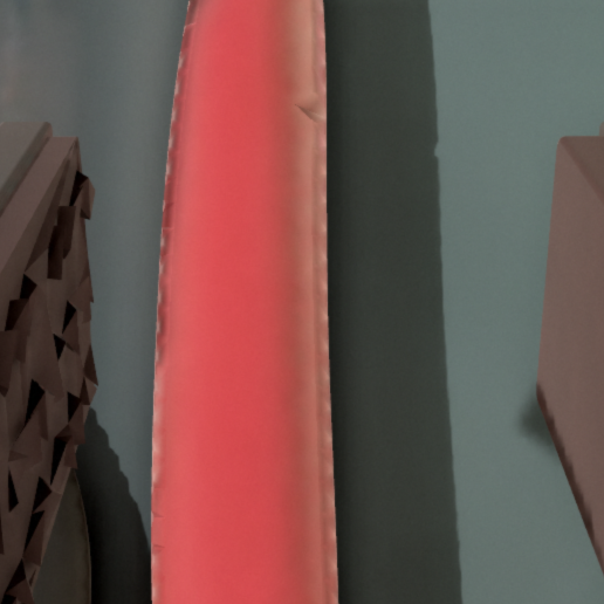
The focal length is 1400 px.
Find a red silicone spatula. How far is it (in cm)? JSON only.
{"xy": [260, 83], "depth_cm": 14.6}
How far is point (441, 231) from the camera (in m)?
0.162
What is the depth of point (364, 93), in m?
0.167
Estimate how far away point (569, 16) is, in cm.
16.8
